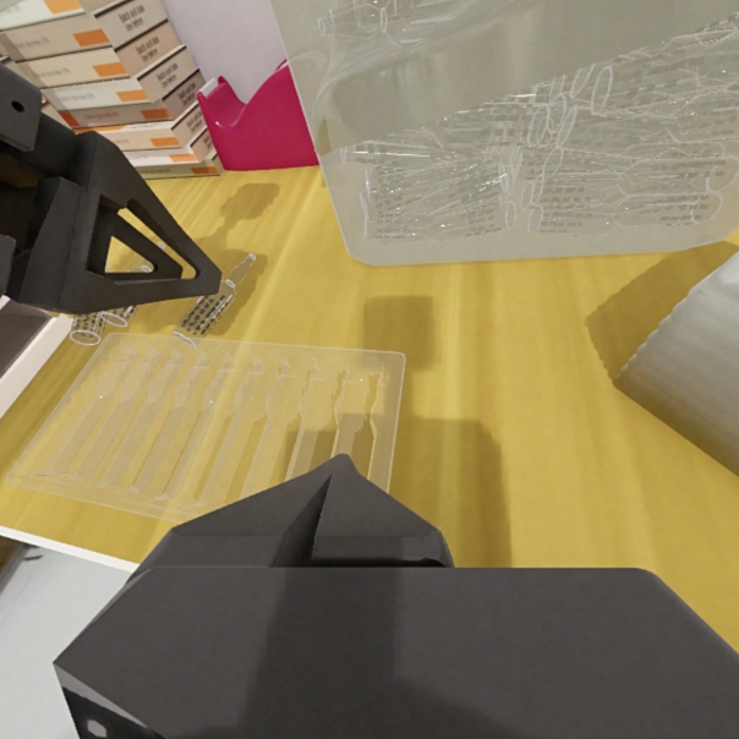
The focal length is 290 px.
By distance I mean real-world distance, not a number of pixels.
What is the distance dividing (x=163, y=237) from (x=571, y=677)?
0.192 meters

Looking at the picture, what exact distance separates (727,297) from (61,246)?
0.728 ft

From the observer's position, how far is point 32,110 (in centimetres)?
8.2

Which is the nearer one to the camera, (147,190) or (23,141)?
(23,141)

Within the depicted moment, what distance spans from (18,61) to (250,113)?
0.193 metres

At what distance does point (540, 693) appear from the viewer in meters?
0.027

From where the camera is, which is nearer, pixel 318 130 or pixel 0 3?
pixel 318 130

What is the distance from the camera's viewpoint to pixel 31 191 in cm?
13.0

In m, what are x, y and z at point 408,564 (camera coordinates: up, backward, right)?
(-0.026, -0.039, 0.005)

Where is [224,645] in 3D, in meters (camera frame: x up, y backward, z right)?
(-0.029, -0.031, -0.016)

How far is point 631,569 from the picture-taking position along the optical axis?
0.122 feet

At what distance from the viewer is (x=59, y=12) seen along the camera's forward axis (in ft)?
0.671

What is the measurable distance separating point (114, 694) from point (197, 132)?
0.402m

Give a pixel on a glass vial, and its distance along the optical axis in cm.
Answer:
(193, 319), 18.6 cm

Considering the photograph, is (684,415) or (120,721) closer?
(120,721)

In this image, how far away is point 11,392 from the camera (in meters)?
0.190

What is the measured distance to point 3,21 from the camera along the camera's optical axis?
218 mm

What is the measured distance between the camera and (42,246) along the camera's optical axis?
0.096 metres
